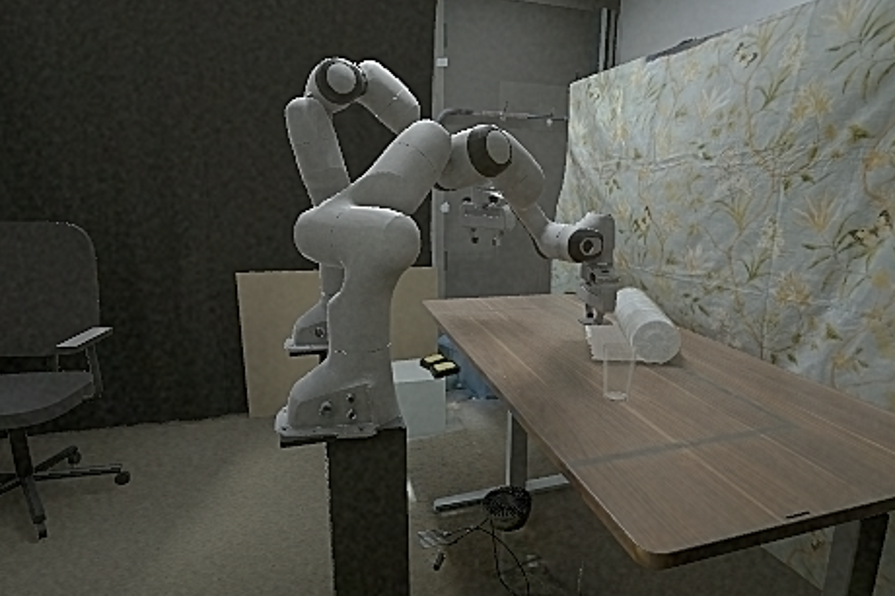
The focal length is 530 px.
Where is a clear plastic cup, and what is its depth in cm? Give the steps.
Position in the image: (613, 365)
Opposite edges: (620, 343), (620, 401)
Apparent span = 401 - 343 = 58 px
True span ≈ 12.4 cm
Distance = focal length × true span / apparent span = 530 × 12.4 / 58 = 113.3 cm
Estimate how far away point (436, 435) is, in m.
2.82
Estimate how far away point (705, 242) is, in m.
1.51
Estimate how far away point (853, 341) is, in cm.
117.3
